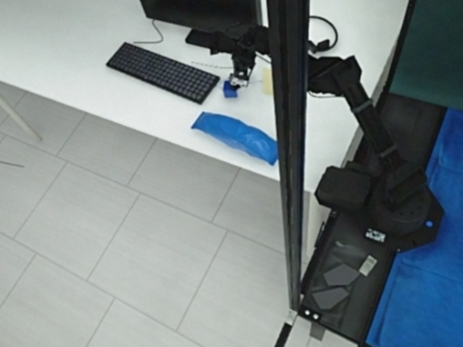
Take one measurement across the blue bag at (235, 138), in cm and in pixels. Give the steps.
Real span: about 9.2 cm
Endpoints: (231, 148), (244, 122)
Span in pixels = sqrt((244 - 231)^2 + (148 - 122)^2) = 29 px
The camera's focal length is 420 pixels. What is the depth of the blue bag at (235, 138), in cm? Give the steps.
Distance from the camera = focal length * real span / span in pixels = 420 * 9.2 / 29 = 133.2 cm
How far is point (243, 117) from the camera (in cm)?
136.7
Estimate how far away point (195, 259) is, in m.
1.931
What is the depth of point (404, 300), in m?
1.001
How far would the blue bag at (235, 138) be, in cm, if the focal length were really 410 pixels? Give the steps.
Distance from the camera = focal length * real span / span in pixels = 410 * 9.2 / 29 = 130.1 cm
